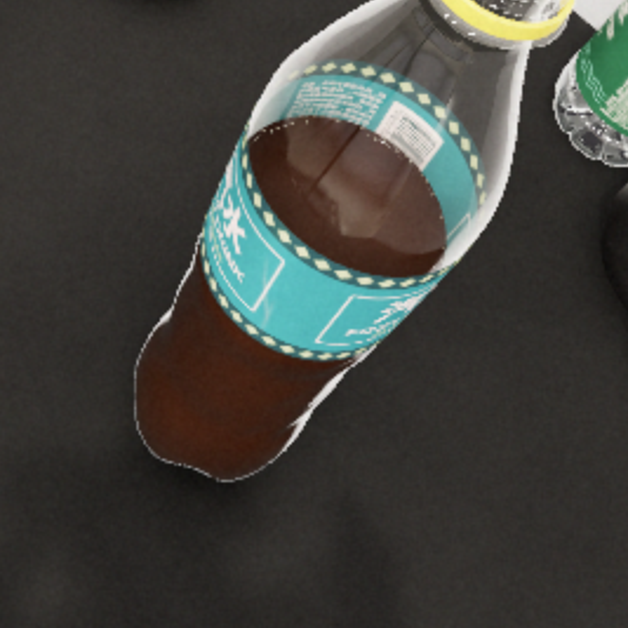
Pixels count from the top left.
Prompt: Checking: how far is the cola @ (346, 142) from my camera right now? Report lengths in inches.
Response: 8.9 in

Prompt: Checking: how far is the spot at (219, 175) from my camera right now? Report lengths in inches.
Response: 17.7 in

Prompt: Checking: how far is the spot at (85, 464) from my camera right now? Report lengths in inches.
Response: 14.7 in

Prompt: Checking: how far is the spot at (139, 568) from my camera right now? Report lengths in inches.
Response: 14.3 in

